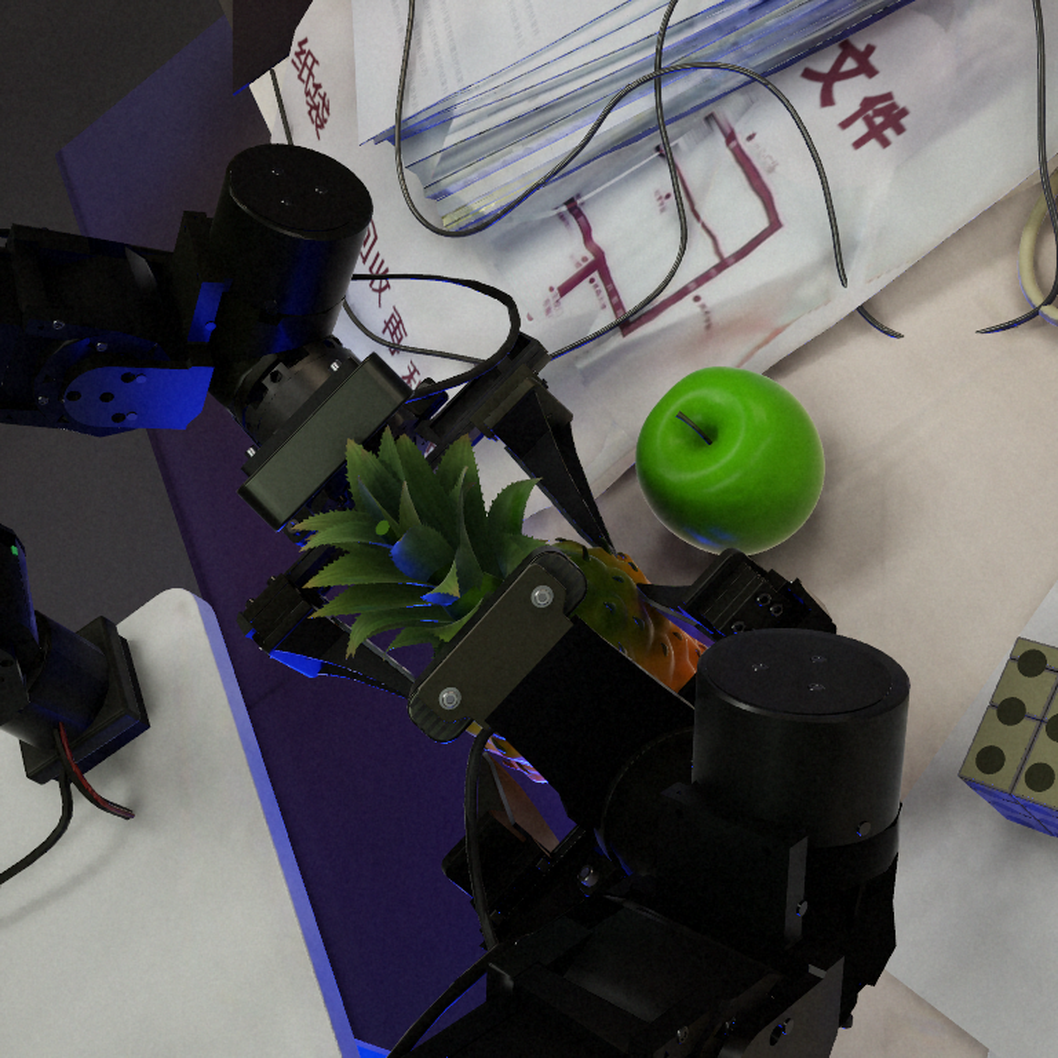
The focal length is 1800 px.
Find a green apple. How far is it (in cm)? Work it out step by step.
Location: (715, 433)
Opposite edges: (664, 395), (797, 528)
Apparent span = √((797 - 664)² + (528 - 395)²) = 188 px
Physical span ≈ 8.1 cm
Distance = focal length × physical span / apparent span = 1800 × 8.1 / 188 = 77.6 cm
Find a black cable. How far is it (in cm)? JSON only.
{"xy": [672, 171], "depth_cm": 85.5}
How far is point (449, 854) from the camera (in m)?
0.65
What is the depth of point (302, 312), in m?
0.75
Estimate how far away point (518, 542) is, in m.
0.67
